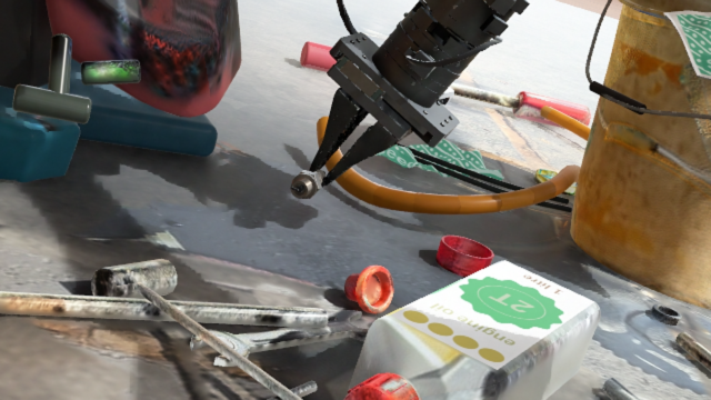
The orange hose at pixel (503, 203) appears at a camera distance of 89 cm.
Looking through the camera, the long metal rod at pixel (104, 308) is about 59 cm away.
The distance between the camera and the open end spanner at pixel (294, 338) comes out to 63 cm.
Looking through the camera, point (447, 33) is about 75 cm away.
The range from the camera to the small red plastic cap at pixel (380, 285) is 72 cm.
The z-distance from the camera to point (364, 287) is 70 cm.
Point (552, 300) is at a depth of 66 cm.
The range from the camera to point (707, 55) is 81 cm.
